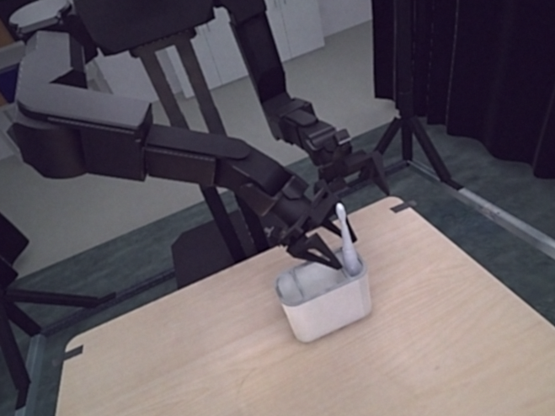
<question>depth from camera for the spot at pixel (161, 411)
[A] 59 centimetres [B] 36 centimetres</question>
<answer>A</answer>
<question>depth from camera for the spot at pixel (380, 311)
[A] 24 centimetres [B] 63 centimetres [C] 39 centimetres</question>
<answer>B</answer>
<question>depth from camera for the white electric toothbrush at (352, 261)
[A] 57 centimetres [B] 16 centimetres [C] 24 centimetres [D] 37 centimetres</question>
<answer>A</answer>
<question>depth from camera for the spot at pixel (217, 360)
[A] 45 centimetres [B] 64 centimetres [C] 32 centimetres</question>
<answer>B</answer>
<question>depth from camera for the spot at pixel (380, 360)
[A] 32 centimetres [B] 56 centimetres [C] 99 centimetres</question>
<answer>B</answer>
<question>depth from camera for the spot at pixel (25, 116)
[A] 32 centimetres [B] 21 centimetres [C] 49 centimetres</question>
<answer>C</answer>
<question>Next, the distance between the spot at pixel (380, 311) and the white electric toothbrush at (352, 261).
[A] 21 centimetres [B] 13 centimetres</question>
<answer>B</answer>
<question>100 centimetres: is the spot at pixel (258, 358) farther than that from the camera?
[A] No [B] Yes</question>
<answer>A</answer>
